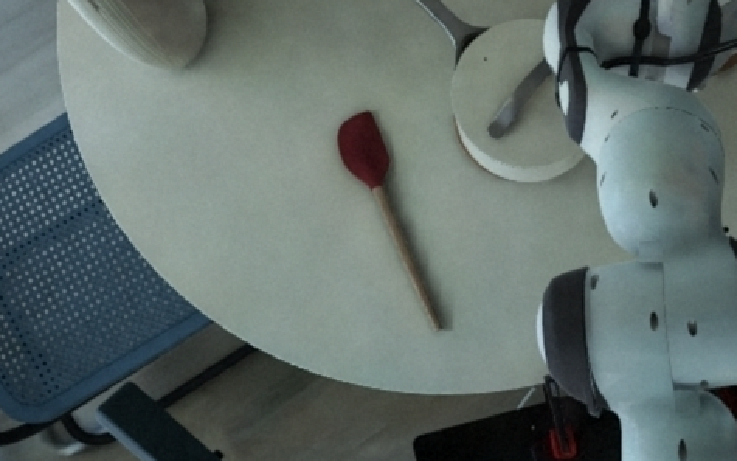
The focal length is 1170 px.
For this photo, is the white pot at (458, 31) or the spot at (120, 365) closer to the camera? the white pot at (458, 31)
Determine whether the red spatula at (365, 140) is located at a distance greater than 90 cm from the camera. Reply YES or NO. YES
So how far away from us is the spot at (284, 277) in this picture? 162 cm
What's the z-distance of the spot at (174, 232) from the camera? 165 cm
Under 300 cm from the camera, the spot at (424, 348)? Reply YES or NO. YES
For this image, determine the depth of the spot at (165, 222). 165 cm
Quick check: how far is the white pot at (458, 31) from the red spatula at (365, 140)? 21 cm
